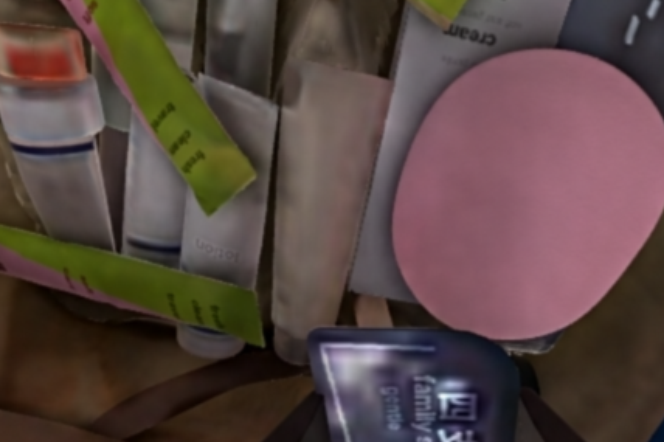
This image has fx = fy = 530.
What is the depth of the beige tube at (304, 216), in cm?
19.3
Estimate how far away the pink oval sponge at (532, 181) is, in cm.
17.1
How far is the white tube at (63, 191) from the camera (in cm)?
18.2
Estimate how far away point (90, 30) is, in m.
0.173
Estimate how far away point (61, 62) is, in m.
0.169
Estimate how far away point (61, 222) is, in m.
0.193
